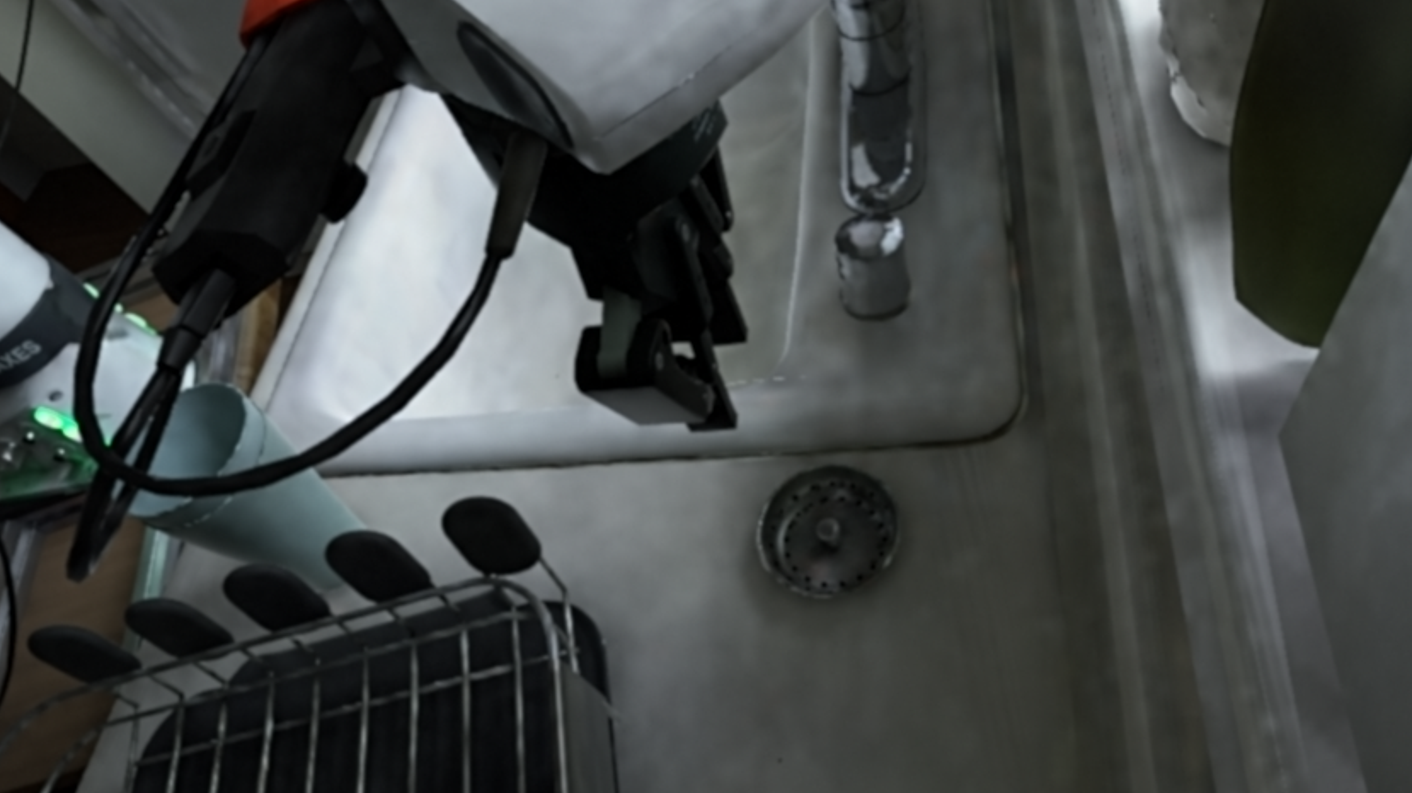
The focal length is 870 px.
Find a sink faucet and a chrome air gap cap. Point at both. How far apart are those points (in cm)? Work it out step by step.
Sink faucet: at (891, 45), depth ≈ 61.1 cm
Chrome air gap cap: at (891, 286), depth ≈ 53.4 cm
Offset in the image plane ≈ 18.7 cm
Depth offset = 61.1 − 53.4 = 7.7 cm
Total distance = √(offset in the image plane² + depth offset²) = √(18.7² + 7.7²) = 20.2 cm
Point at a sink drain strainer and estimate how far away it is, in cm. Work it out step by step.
Pixel: (840, 538)
Edge pixels: (756, 530), (900, 530)
Size in pixels = 900 − 756 = 144 px
Actual size ≈ 7.8 cm
Distance from the camera = focal length × actual size ÷ size in pixels = 870 × 7.8 ÷ 144 = 47.1 cm
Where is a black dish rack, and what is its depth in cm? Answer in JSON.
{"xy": [281, 783], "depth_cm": 49.7}
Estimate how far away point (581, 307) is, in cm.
92.5
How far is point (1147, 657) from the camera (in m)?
0.345
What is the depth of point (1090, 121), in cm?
48.9
